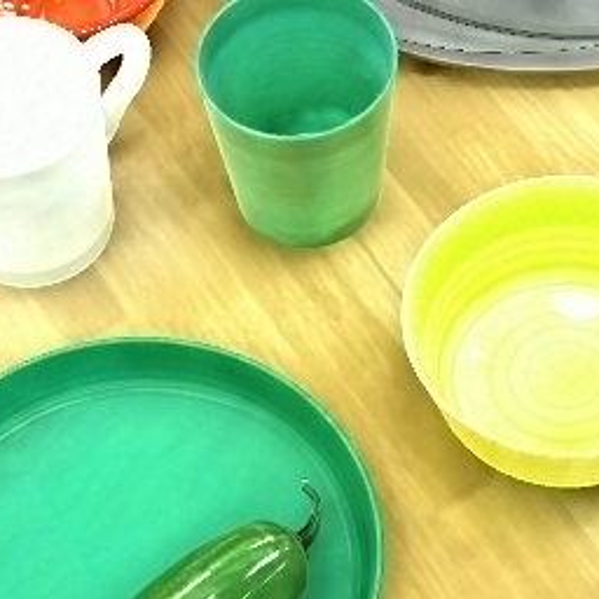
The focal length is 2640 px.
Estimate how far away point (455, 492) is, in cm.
96.7
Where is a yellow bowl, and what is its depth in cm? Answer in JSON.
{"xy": [583, 389], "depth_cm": 97.9}
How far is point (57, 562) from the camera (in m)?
0.96
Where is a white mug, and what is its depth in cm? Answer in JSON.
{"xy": [43, 129], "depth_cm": 104.0}
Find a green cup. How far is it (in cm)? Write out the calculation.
Location: (288, 73)
Opposite edges: (211, 124), (390, 124)
Size in the image = 390 - 211 = 179 px
Real size: about 6.7 cm
Distance from the camera = focal length * real size / size in the image = 2640 * 6.7 / 179 = 98.8 cm
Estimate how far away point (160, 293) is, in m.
1.02
